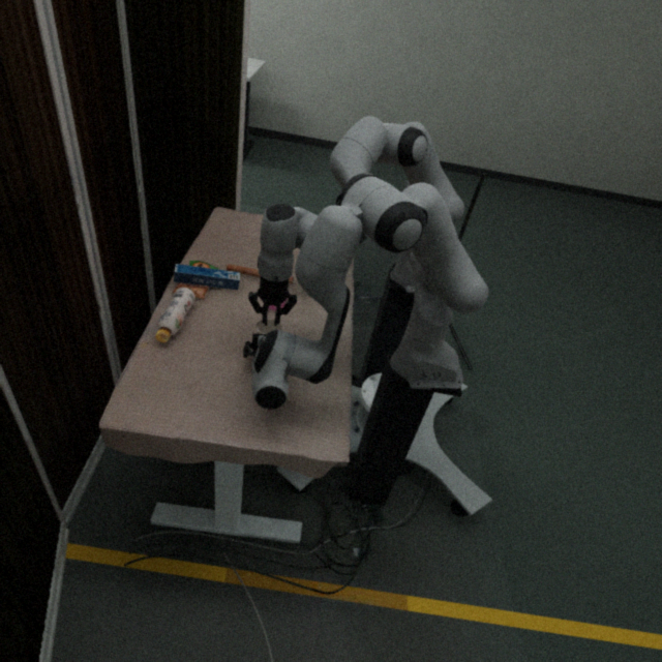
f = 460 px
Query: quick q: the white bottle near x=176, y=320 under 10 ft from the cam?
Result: yes
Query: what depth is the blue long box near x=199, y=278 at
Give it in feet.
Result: 5.0 ft
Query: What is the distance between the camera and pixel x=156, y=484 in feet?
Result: 5.6 ft
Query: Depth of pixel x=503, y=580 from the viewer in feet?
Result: 5.4 ft
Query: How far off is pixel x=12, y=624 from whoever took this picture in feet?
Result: 3.5 ft
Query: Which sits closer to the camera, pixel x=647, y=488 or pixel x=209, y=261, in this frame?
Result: pixel x=209, y=261
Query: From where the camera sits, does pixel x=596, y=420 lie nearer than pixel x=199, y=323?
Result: no
